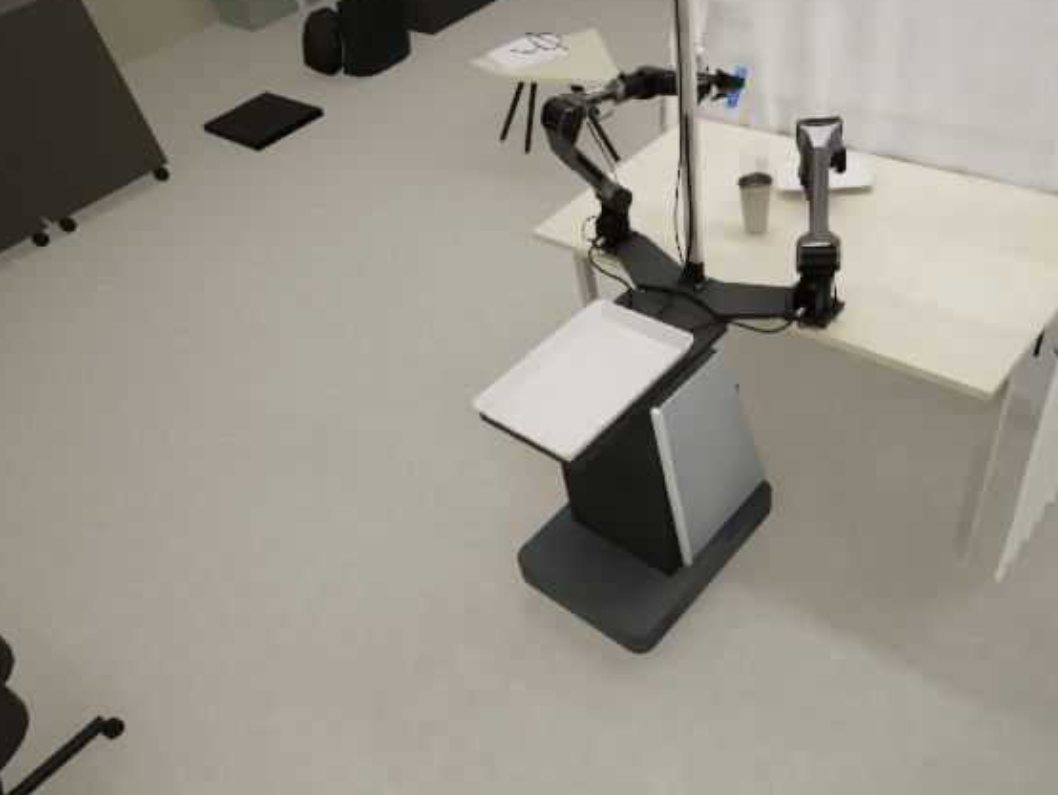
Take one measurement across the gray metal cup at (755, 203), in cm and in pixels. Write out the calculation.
Physical span: about 16.5 cm
Endpoints: (755, 172), (755, 236)
Span in the image = 236 - 172 = 64 px
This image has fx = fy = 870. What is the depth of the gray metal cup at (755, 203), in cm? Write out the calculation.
Distance = focal length * physical span / span in the image = 870 * 16.5 / 64 = 224.3 cm
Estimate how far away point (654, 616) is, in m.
2.299
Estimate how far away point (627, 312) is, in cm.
211.2
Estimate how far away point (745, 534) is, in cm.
250.8
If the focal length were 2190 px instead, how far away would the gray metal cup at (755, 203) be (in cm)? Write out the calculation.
Distance = focal length * physical span / span in the image = 2190 * 16.5 / 64 = 564.6 cm
